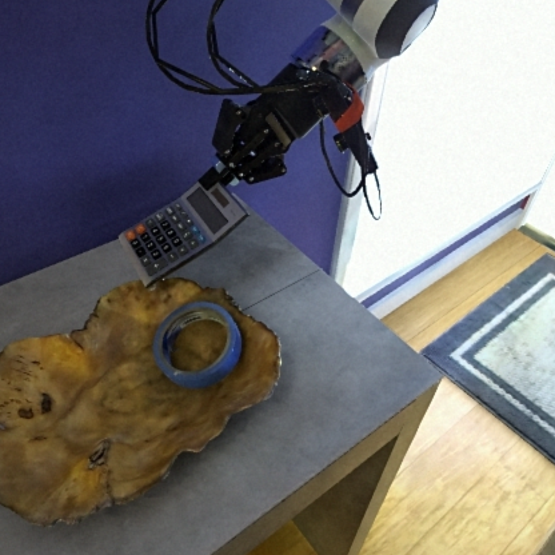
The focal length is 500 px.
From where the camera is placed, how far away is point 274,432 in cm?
52.9

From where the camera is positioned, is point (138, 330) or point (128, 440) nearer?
point (128, 440)

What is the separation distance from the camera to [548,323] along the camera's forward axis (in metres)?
1.651

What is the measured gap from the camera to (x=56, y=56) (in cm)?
57.9

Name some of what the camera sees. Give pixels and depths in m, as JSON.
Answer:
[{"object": "brown bowl", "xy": [43, 408], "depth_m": 0.504}, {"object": "blue tape roll", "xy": [218, 368], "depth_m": 0.531}, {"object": "calculator", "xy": [195, 211], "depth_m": 0.613}]

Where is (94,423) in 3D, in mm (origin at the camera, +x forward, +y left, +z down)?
(512, 188, 150)

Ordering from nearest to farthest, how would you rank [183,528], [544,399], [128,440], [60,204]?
[183,528] < [128,440] < [60,204] < [544,399]

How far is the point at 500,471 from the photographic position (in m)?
1.291

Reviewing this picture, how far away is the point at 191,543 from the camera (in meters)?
0.449

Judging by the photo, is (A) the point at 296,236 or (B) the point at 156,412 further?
(A) the point at 296,236

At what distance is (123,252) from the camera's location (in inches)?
28.33

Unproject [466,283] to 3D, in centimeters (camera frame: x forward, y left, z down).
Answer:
(178.1, -66.7, 2.2)

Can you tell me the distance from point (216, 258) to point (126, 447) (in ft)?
1.026

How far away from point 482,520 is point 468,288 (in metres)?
0.804

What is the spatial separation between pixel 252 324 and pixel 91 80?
0.357m

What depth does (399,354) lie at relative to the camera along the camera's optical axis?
609 millimetres

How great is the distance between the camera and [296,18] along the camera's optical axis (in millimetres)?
764

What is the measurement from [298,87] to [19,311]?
17.24 inches
